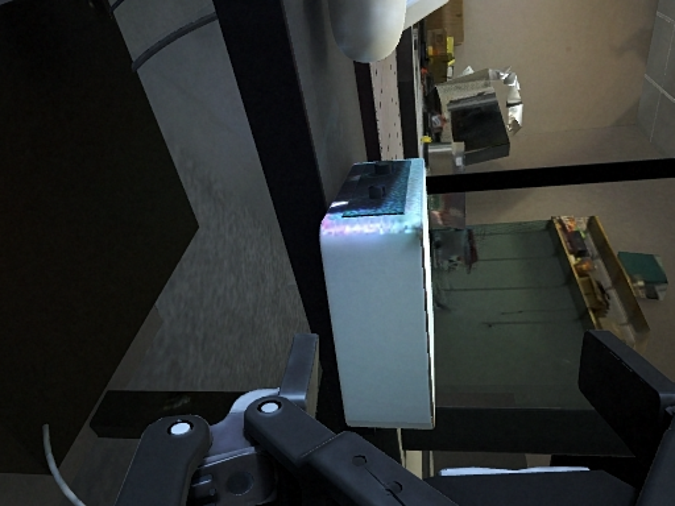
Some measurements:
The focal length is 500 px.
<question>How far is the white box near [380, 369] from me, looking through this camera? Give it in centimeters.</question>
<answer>23</answer>
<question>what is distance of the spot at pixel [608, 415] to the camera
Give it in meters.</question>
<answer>0.14</answer>
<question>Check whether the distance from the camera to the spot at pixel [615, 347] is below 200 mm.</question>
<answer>yes</answer>
